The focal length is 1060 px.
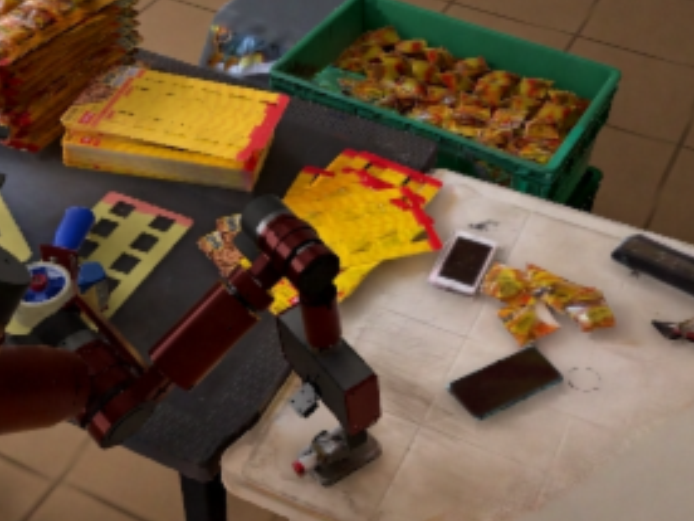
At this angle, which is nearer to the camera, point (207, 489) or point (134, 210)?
point (207, 489)

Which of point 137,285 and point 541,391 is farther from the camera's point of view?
point 137,285

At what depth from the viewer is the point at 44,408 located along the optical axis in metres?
1.025

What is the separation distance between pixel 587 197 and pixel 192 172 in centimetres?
90.4

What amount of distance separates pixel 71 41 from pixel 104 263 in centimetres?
44.1

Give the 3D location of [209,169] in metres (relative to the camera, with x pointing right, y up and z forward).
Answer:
(-0.227, 0.150, 1.760)

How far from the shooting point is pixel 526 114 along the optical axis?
212.1 cm

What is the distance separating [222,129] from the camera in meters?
1.780

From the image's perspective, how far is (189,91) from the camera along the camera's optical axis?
1857 mm

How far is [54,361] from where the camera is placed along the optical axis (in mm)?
1053

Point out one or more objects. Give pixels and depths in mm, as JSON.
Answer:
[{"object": "fanned yellow cards", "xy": [406, 217], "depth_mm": 1739}, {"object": "filled display card", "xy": [23, 1], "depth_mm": 1792}, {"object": "black phone", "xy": [479, 388], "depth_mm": 1497}]

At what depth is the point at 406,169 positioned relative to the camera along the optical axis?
1844mm

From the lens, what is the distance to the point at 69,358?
1089mm

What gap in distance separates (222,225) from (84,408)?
24.47 inches

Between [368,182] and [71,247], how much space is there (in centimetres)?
50.9

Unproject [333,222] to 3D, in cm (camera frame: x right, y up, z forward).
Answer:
(-2.3, 6.1, 172.6)

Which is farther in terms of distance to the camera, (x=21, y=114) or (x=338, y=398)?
(x=21, y=114)

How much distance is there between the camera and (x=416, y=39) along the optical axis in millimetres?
2335
